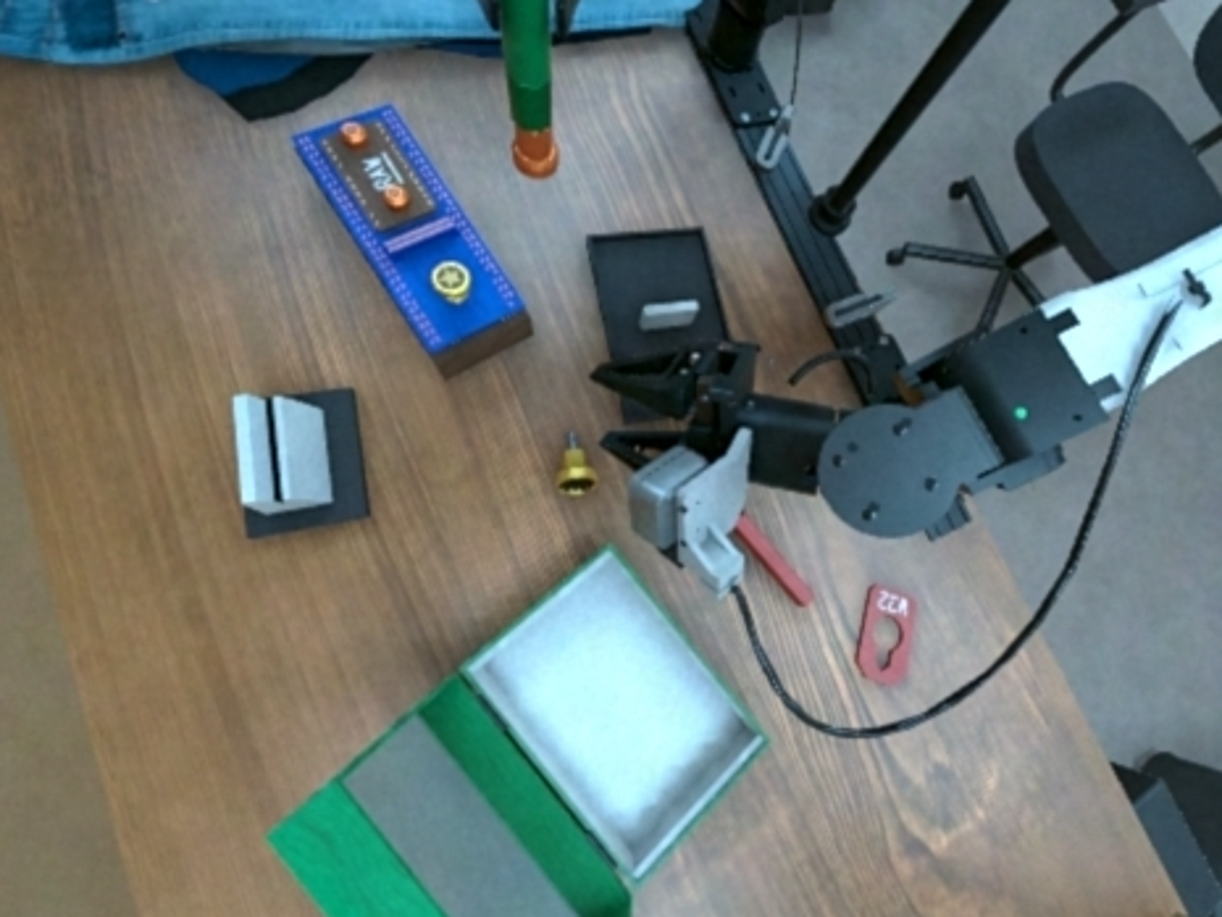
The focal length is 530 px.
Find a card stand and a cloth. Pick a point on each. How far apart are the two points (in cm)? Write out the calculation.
Card stand: at (287, 484), depth ≈ 41.7 cm
Cloth: at (332, 69), depth ≈ 55.1 cm
Difference in the image plane ≈ 42.2 cm
Depth difference = 55.1 - 41.7 = 13.4 cm
Total distance = √(difference in the image plane² + depth difference²) = √(42.2² + 13.4²) = 44.3 cm
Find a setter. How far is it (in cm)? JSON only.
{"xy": [521, 22], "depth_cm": 23.8}
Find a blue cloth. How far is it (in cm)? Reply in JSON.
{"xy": [261, 69], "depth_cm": 52.7}
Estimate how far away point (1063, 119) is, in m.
1.191
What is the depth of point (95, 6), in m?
0.492
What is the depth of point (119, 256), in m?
0.474
